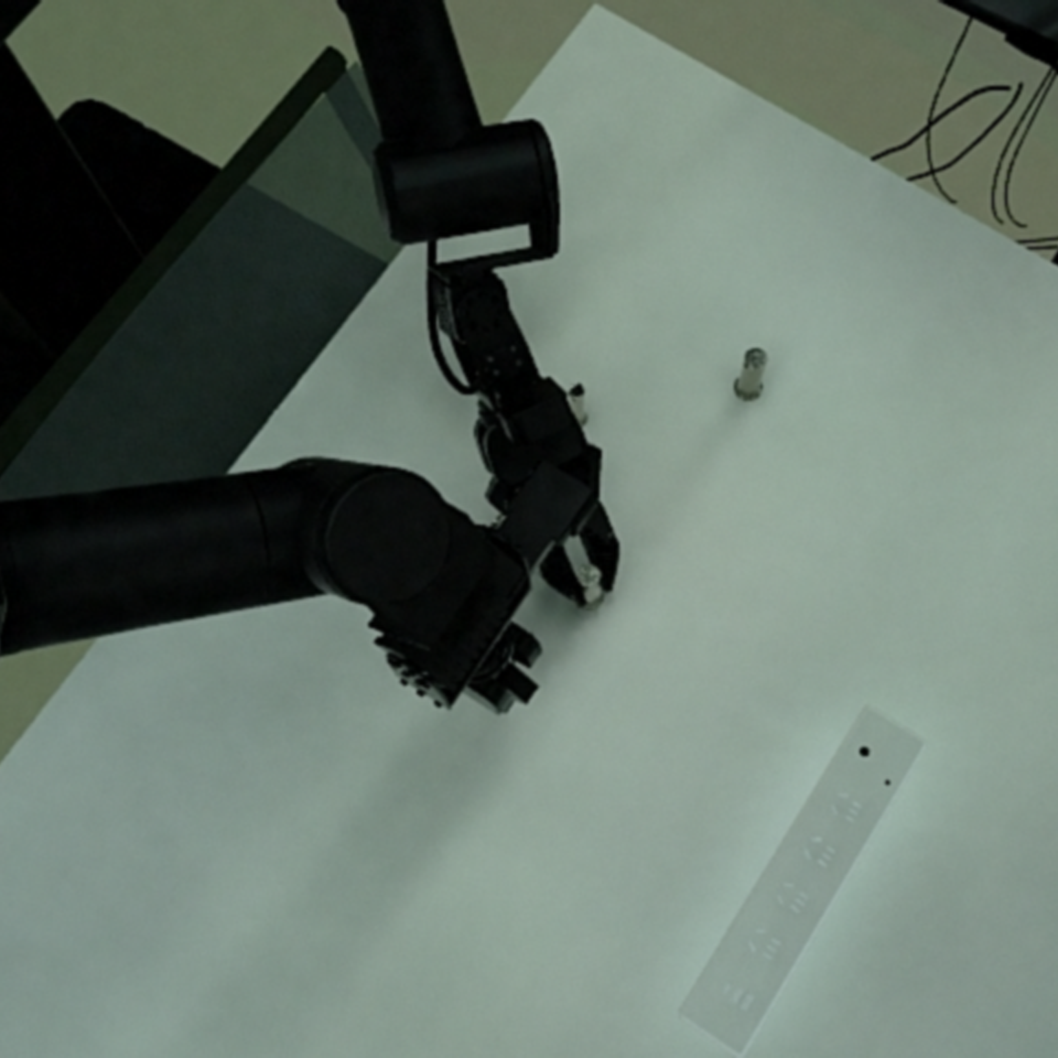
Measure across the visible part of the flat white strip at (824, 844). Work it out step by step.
Real size ≈ 29.1 cm
Opposite edges: (709, 1037), (897, 723)
Size in pixels = sqrt((897 - 709)^2 + (1037 - 723)^2) = 366 px
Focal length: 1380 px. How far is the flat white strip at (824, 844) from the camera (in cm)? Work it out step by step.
Distance = focal length * real size / size in pixels = 1380 * 29.1 / 366 = 109.7 cm
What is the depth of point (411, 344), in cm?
122.5
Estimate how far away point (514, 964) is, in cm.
107.6
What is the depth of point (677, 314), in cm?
124.6
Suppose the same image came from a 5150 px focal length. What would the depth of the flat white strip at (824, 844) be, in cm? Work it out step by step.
Distance = focal length * real size / size in pixels = 5150 * 29.1 / 366 = 409.5 cm
